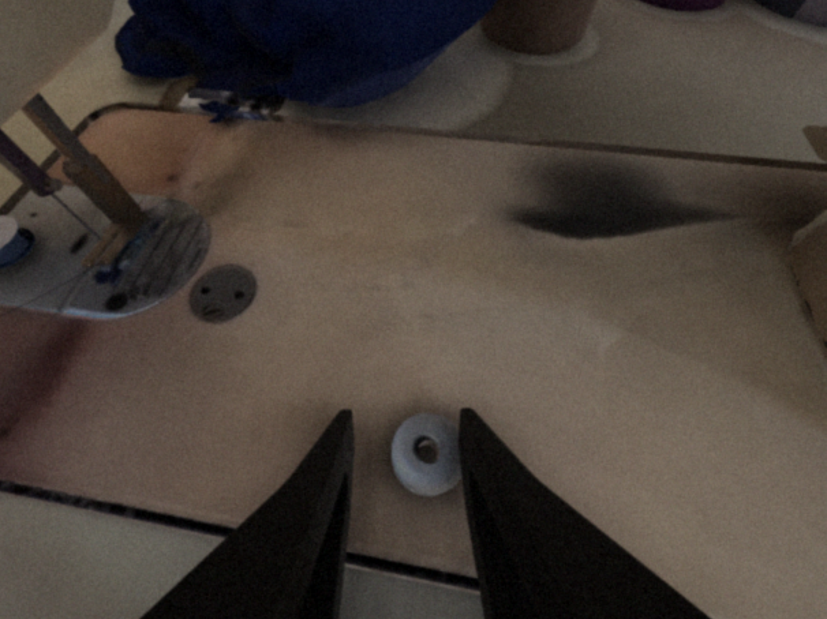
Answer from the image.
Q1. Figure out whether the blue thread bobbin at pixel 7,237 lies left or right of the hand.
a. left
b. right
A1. a

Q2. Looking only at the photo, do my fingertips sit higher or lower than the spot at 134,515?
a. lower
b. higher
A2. b

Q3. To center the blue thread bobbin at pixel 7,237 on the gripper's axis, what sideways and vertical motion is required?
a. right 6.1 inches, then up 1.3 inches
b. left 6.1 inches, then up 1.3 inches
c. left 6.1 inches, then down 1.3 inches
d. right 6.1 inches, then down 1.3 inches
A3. b

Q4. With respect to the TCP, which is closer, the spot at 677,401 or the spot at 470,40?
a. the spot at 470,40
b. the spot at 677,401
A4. b

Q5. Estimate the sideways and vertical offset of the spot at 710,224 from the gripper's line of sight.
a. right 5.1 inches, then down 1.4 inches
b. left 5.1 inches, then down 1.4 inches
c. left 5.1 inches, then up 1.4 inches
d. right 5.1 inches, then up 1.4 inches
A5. d

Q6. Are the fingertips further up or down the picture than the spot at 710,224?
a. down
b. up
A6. a

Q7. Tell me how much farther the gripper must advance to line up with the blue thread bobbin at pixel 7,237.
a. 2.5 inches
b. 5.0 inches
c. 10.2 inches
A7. a

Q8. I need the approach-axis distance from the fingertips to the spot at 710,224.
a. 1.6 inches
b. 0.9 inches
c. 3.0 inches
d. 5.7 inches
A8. c

